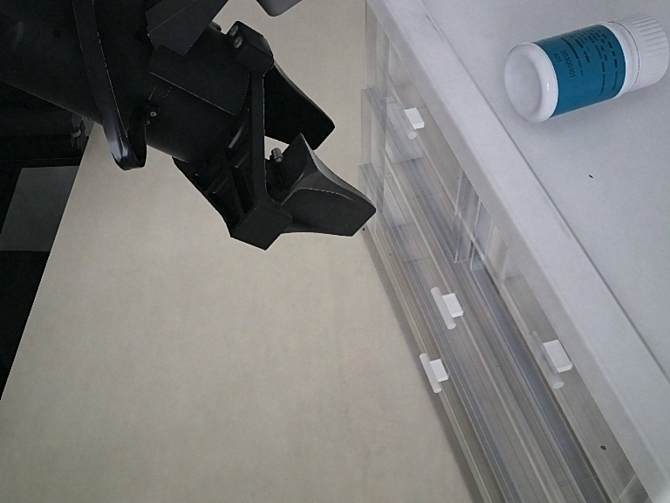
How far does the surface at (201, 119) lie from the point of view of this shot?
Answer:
Approx. 342 mm
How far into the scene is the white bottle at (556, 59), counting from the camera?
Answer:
Approx. 350 mm
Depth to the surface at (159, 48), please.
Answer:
Approx. 317 mm
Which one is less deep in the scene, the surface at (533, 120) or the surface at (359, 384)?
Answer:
The surface at (533, 120)
